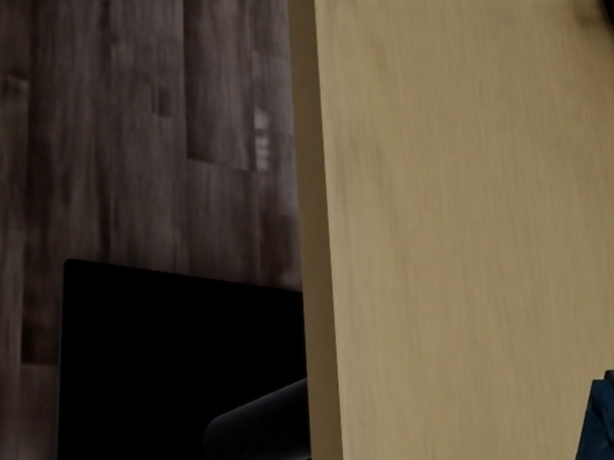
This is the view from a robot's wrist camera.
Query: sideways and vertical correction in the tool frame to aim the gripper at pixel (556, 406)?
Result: It's 103 mm right and 121 mm down in the gripper's frame.
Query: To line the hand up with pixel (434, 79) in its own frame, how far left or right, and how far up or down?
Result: You'd move 61 mm right and 23 mm down.
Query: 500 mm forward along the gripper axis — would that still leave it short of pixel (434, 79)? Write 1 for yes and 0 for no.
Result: 0
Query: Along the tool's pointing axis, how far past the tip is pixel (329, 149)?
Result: 201 mm.
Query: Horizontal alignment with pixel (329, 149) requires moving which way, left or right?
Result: Going by the photo, right.
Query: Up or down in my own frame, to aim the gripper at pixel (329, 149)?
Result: Move the gripper down.
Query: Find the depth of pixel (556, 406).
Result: 341 mm.
